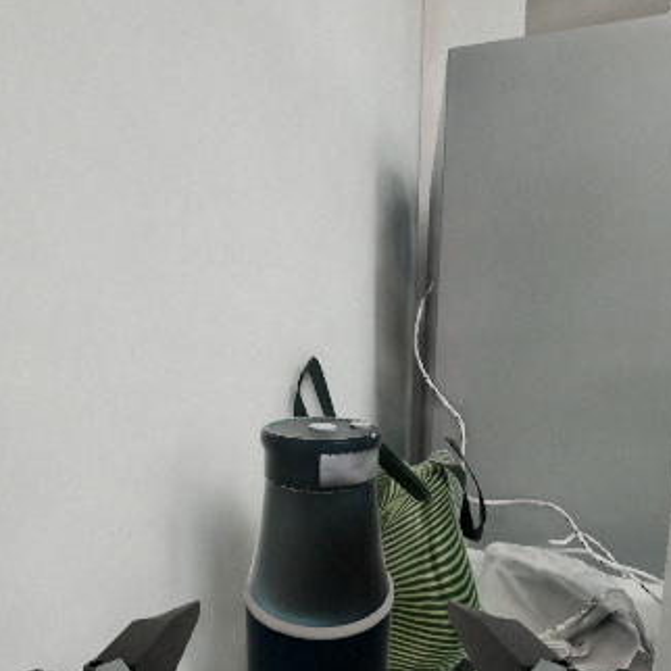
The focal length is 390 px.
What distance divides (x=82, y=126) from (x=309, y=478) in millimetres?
212

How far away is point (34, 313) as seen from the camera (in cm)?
17.3

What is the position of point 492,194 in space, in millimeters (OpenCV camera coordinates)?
(226, -196, 635)

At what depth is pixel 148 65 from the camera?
9.94 inches

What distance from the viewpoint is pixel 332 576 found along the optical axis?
7.57 inches

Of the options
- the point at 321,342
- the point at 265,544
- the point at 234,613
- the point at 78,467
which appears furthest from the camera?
the point at 321,342

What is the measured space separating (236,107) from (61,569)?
0.344 meters

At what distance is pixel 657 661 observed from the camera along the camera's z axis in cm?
32.2

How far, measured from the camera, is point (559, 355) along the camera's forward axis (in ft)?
1.975

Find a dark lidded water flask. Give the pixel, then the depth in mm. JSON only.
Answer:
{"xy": [319, 563], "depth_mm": 193}

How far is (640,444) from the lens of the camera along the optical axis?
22.60 inches

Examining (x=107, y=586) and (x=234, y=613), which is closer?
(x=107, y=586)

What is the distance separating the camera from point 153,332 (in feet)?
0.784

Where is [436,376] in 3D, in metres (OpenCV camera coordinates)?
(0.155, 0.074, 0.629)

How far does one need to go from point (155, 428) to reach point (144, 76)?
0.209 m

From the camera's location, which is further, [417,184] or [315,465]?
[417,184]

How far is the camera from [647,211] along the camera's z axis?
599 mm

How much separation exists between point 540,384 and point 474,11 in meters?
1.120
